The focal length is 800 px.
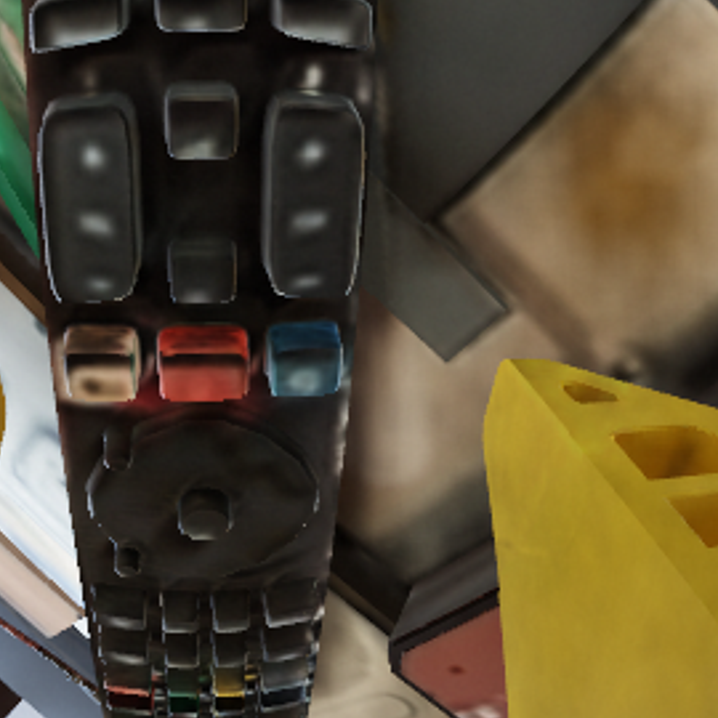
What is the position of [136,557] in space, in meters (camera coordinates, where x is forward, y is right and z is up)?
(0.139, -0.038, -0.037)

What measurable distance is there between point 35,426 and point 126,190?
3.55 inches

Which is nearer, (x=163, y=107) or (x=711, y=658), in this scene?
(x=711, y=658)

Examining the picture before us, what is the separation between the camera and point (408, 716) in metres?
0.180

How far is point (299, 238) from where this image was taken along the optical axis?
10.9 cm

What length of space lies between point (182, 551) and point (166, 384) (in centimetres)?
4.1

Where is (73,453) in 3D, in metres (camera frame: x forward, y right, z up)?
(0.130, -0.047, -0.017)

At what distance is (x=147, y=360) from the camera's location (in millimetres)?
122

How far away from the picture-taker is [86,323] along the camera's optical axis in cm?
11.7

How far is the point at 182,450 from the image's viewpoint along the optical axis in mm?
129

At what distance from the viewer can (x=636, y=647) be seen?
0.060 m

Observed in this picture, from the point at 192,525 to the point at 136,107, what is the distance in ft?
0.229

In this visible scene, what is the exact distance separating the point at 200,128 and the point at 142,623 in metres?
0.097

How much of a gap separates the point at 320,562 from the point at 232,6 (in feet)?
0.345

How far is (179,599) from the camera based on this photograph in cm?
15.1

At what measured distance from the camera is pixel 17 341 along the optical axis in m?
0.157

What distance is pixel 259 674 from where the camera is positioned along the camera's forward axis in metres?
0.171

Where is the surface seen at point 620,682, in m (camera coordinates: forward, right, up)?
(0.063, 0.023, -0.028)

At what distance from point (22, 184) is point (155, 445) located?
0.154 ft
